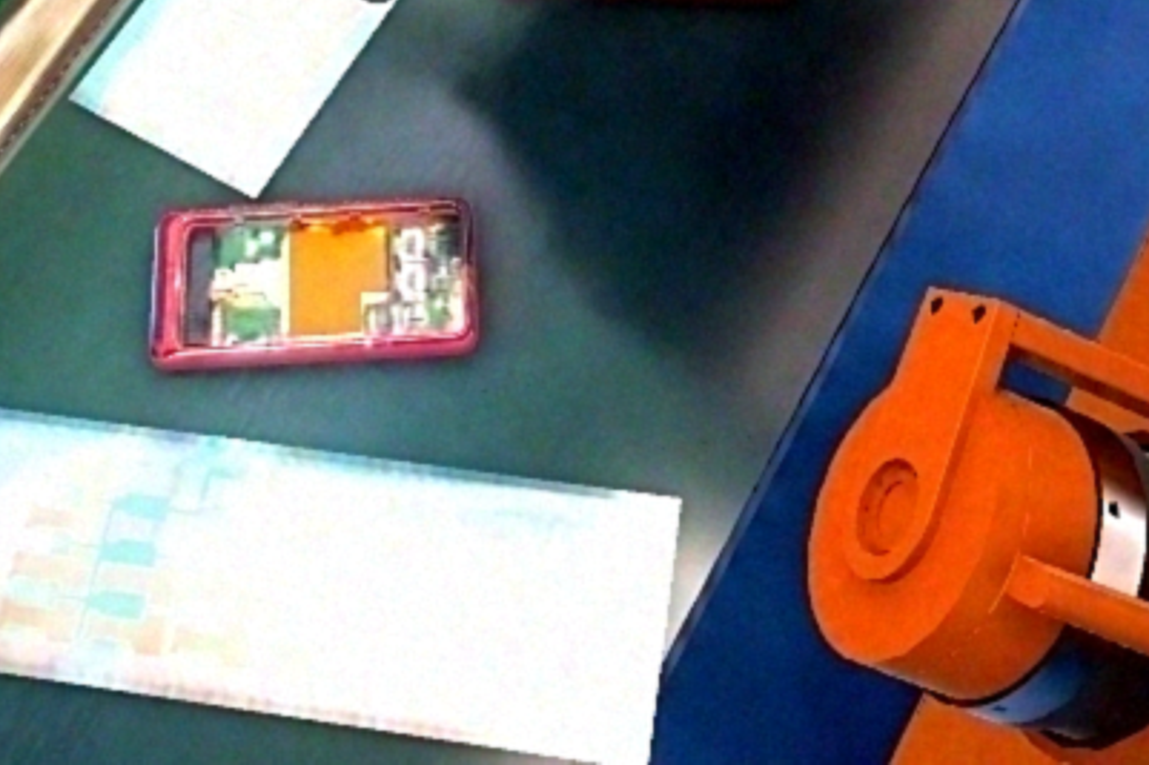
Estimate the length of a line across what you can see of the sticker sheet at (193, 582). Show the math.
Actual size ≈ 9.6 cm
Endpoints: (178, 699), (213, 435)
Size in pixels = sqrt((213 - 178)^2 + (699 - 435)^2) = 266 px
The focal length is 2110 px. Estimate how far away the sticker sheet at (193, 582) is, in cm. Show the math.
Depth = focal length * actual size / size in pixels = 2110 * 9.6 / 266 = 76.2 cm
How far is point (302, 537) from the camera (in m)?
0.758
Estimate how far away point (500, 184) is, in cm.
83.2
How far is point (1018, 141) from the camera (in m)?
1.631
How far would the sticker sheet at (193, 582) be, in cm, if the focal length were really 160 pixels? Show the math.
Depth = focal length * actual size / size in pixels = 160 * 9.6 / 266 = 5.8 cm
